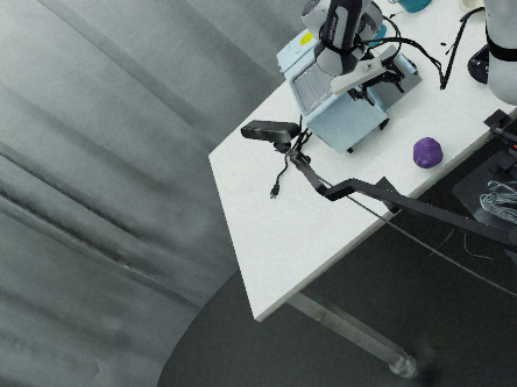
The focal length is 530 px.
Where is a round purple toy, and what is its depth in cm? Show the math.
Position in the image: (426, 156)
Edge pixels: (428, 137), (428, 168)
Apparent span = 168 - 137 = 31 px
Actual span: about 8.5 cm
Depth = focal length * actual span / apparent span = 530 * 8.5 / 31 = 145.3 cm
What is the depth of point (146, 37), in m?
2.208
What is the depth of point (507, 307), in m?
1.830
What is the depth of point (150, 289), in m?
2.881
